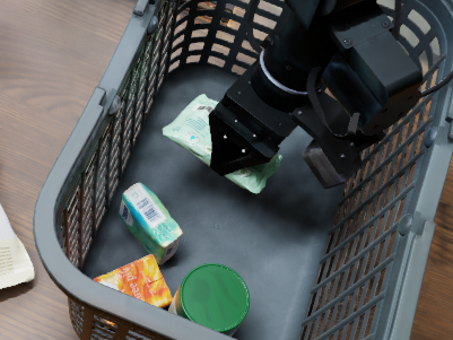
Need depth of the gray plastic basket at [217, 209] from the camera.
~1.050 meters

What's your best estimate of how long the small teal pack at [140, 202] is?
~0.079 meters

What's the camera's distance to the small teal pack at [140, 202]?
~0.987 meters

